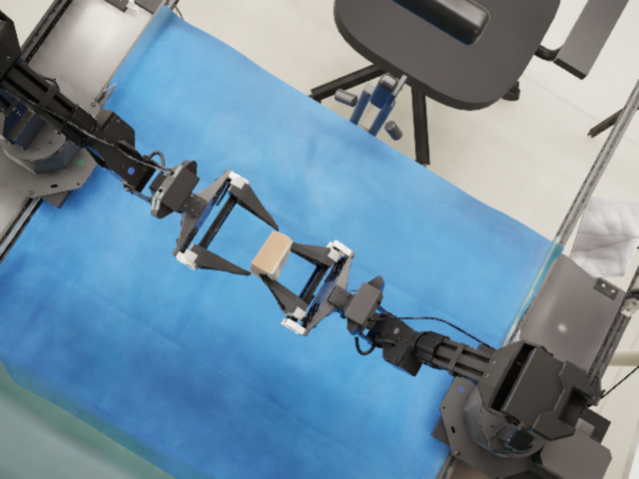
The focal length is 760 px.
### please estimate depth for the spot at pixel (206,320)
Options: 1.3 m | 2.0 m
1.3 m

### distance from camera to the spot at pixel (143,360)?
Options: 0.7 m | 1.3 m
1.3 m

### Nearer to camera: the spot at pixel (534,239), or the spot at pixel (536,18)?
Options: the spot at pixel (534,239) | the spot at pixel (536,18)
the spot at pixel (534,239)

### Tell me the distance between the camera and the spot at pixel (239,467).
Options: 1.3 m | 2.8 m | 0.6 m
1.3 m

